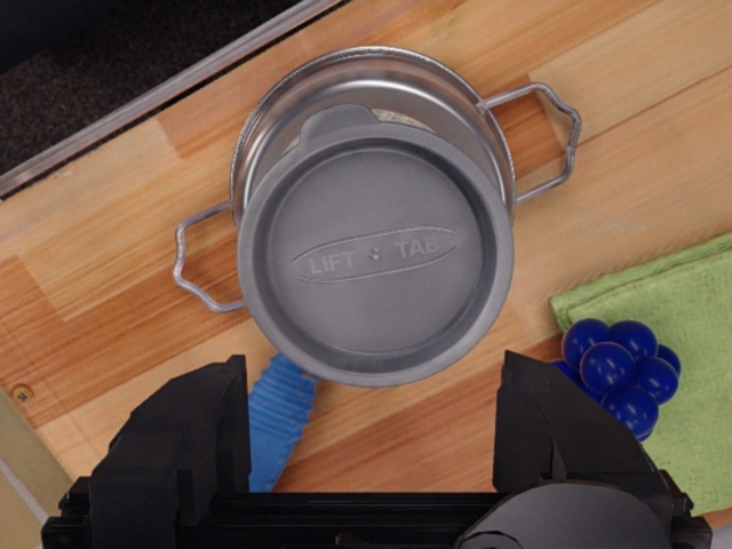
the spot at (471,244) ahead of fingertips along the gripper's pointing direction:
1.4 inches
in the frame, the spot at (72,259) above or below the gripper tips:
above
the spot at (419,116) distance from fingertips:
4.0 inches
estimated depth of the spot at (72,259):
10.6 inches
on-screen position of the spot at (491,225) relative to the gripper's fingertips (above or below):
above
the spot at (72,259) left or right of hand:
left
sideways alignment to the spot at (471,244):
right 0.9 inches
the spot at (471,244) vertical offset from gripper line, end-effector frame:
up 1.0 inches
